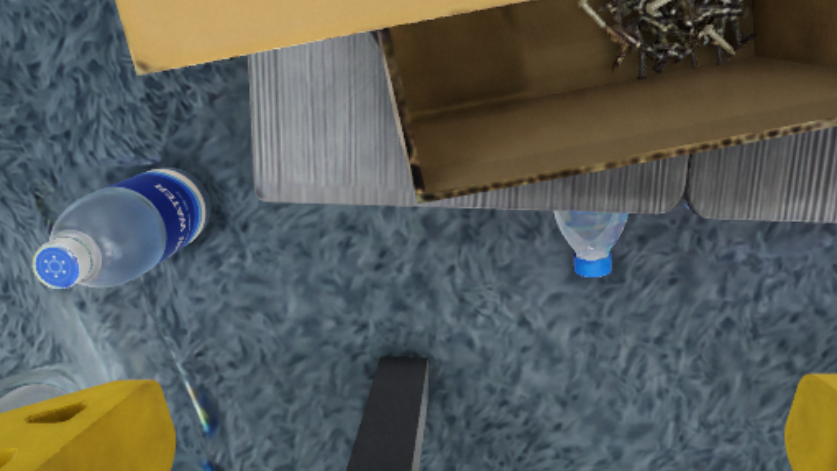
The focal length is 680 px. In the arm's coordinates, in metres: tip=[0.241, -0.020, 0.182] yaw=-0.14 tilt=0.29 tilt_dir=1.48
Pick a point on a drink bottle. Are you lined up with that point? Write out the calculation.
Drink bottle: pixel (135, 224)
Where the gripper would land: (474, 158)
Error right in the picture ≈ -0.228 m
Error up in the picture ≈ -0.060 m
Picture right, in the arm's axes = (cos(yaw), sin(yaw)) = (cos(-0.14), sin(-0.14)) = (0.990, -0.140)
Picture up, in the arm's axes = (-sin(yaw), cos(yaw)) = (0.140, 0.990)
Move = error right * picture right + error up * picture up = -0.228 * (0.990, -0.140) + (-0.060) * (0.140, 0.990) = (-0.234, -0.027) m
New position = tip + move = (0.241, -0.020) + (-0.234, -0.027) = (0.007, -0.047) m
Length of the move = sqrt((-0.234)^2 + (-0.027)^2) = 0.236 m
Lined up (within 0.02 m)? 0.236 >= 0.02, so no
